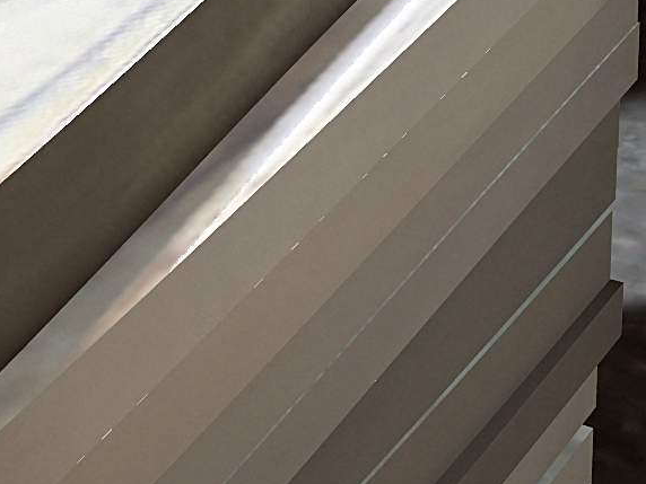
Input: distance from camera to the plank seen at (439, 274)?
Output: 30.5 centimeters.
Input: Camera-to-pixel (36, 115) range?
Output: 22.6 centimeters.
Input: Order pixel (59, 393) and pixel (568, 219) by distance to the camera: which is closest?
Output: Pixel (59, 393).
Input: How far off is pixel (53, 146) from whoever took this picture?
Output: 22.3 centimeters.
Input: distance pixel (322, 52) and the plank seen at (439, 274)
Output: 4.4 centimeters.
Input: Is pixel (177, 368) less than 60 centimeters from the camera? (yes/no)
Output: Yes.
